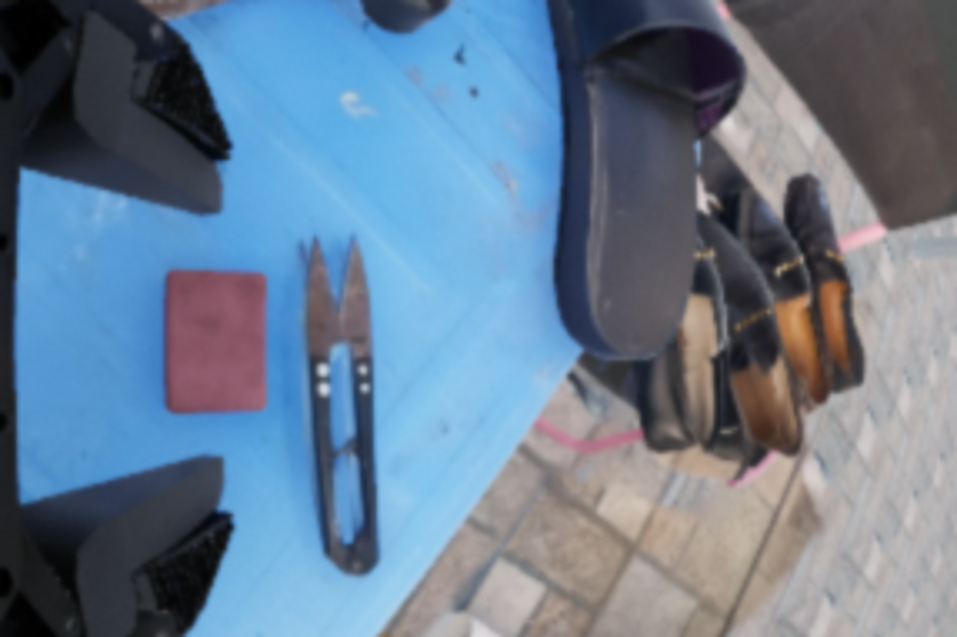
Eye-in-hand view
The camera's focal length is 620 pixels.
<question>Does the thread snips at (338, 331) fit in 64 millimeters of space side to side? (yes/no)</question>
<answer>yes</answer>
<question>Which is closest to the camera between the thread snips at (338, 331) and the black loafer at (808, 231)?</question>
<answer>the thread snips</answer>
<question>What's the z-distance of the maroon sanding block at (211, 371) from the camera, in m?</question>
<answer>~0.215 meters</answer>
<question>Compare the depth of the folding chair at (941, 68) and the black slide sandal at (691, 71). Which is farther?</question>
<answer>the folding chair</answer>
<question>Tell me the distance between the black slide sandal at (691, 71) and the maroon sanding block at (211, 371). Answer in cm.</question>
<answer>~31.8 centimeters</answer>
